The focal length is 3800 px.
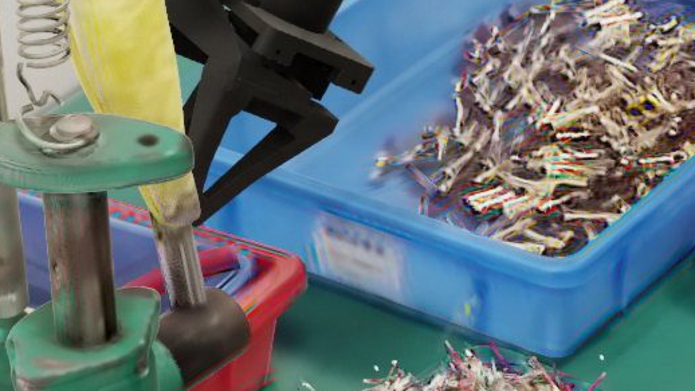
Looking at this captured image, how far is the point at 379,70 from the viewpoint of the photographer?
197.3 centimetres

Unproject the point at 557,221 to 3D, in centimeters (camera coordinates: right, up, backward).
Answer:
(10.3, -1.3, -186.7)

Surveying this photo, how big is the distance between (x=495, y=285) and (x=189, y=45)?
0.620ft

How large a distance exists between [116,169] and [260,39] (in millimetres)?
352

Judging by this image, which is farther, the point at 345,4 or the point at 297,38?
the point at 345,4

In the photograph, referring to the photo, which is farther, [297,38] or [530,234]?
[530,234]

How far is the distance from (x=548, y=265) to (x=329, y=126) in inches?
5.12

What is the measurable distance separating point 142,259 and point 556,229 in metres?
0.219

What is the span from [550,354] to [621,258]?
56mm

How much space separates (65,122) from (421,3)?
2.395ft

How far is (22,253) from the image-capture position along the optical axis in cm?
133.8

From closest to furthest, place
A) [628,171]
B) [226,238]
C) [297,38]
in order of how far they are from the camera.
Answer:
[297,38]
[226,238]
[628,171]

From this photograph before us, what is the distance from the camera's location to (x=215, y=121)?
163.7cm

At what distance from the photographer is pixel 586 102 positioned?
6.373ft

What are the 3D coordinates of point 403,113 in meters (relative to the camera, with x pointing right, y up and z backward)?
(0.029, 0.042, -1.970)

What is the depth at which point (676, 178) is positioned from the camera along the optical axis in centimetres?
178.2

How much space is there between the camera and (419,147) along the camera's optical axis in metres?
1.930

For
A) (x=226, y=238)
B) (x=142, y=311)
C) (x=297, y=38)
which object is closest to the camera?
(x=142, y=311)

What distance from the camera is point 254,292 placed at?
174.8 centimetres

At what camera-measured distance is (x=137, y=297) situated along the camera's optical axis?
1344mm

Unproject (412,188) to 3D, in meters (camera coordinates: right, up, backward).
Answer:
(0.033, 0.003, -1.903)

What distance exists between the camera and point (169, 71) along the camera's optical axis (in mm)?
1363

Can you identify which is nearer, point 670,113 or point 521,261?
point 521,261
